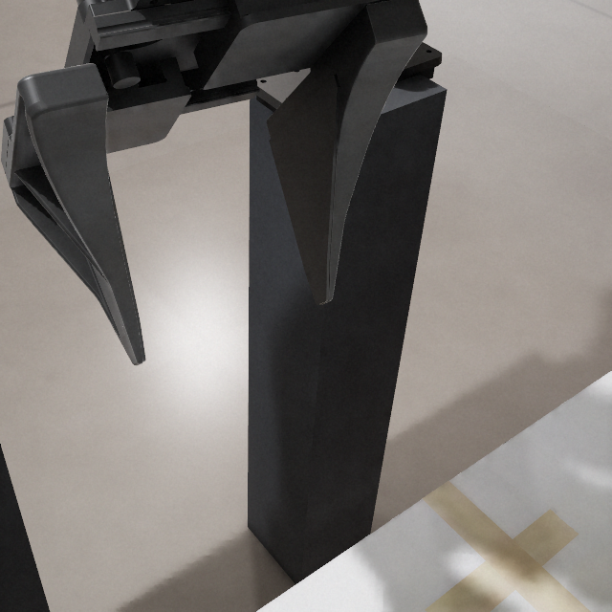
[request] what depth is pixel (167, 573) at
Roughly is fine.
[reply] Pixel (167, 573) sits about 134 cm away.
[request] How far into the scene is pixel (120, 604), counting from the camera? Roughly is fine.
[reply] Somewhere near 130 cm.
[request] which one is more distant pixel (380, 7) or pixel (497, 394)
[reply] Pixel (497, 394) is the more distant one.
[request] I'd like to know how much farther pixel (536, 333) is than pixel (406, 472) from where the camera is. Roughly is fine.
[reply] Roughly 28 cm.
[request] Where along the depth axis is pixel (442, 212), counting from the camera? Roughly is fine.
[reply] It's about 209 cm away.
